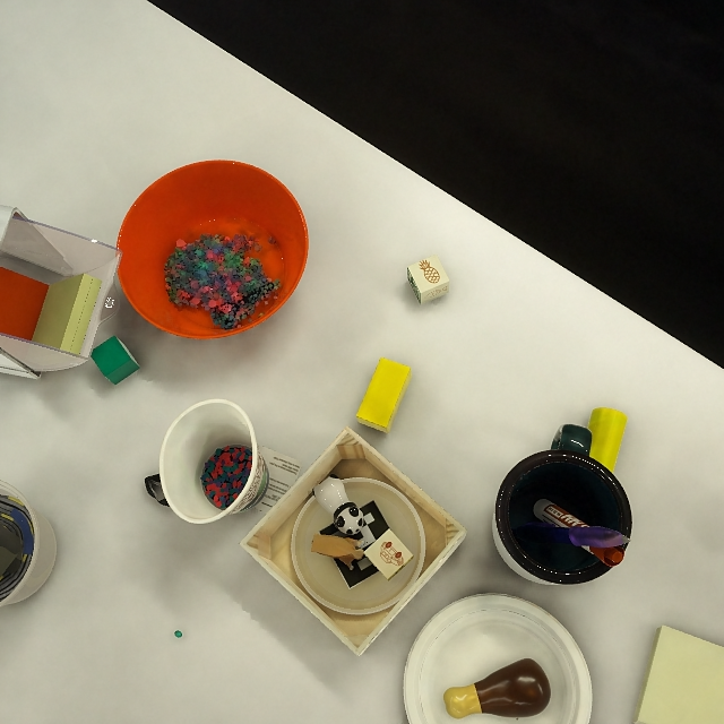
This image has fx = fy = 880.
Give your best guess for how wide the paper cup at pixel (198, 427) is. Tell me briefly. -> About 3.1 inches, judging by the image.
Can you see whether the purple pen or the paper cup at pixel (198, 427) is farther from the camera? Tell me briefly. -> The paper cup.
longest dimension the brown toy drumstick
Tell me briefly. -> 3.3 inches or so.
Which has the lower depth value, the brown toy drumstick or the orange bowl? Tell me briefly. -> The brown toy drumstick is nearer the lens.
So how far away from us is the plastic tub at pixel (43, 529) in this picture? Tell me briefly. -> That's 29.8 inches.
